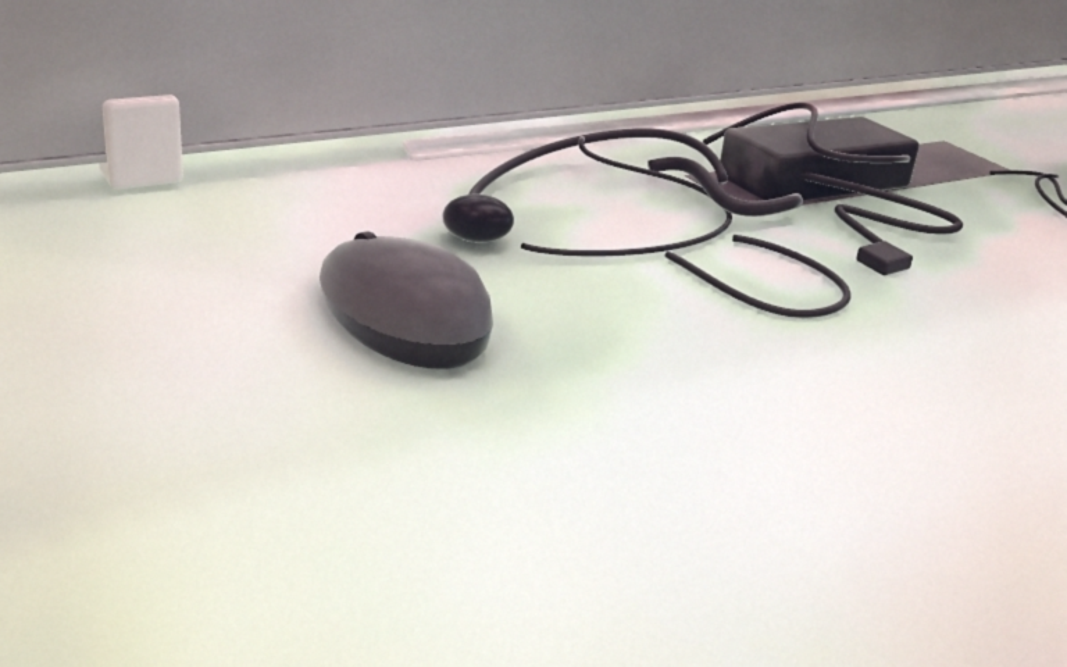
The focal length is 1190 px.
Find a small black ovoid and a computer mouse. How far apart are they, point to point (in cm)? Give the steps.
Small black ovoid: at (477, 220), depth ≈ 62.5 cm
Computer mouse: at (388, 302), depth ≈ 51.4 cm
Gap across the image ≈ 5.7 cm
Depth gap = 62.5 - 51.4 = 11.1 cm
Distance = √(gap across the image² + depth gap²) = √(5.7² + 11.1²) = 12.5 cm
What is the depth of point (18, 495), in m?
0.421
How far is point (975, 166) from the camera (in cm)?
83.4
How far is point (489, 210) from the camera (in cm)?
62.6
